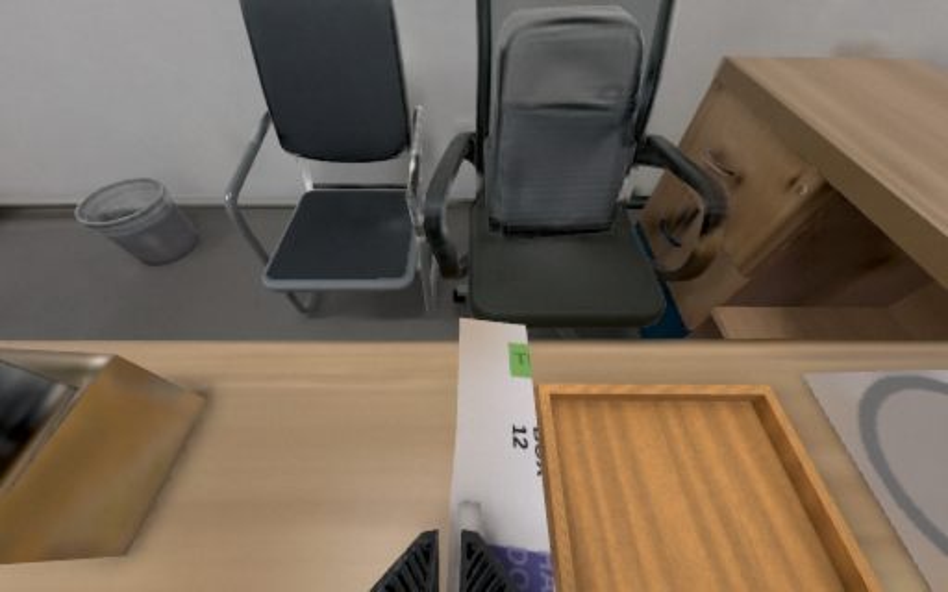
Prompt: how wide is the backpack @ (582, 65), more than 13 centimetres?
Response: yes

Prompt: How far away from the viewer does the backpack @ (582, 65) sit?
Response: 64.2 centimetres

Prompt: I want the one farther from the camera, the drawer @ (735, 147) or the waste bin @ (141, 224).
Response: the waste bin

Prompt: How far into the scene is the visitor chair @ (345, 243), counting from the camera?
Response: 97.3 centimetres

